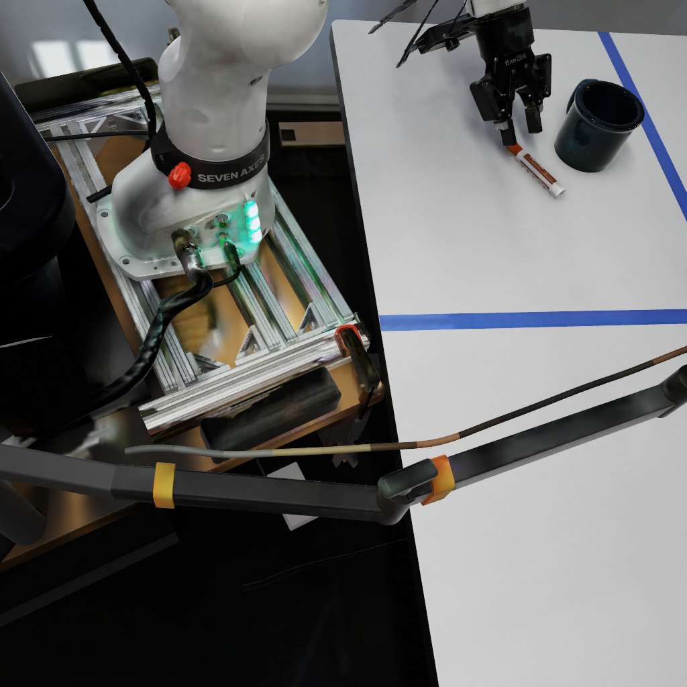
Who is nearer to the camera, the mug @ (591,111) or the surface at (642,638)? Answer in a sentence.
The surface at (642,638) is closer.
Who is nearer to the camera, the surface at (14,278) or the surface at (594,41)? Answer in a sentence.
The surface at (14,278) is closer.
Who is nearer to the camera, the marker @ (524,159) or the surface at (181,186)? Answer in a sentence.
The surface at (181,186) is closer.
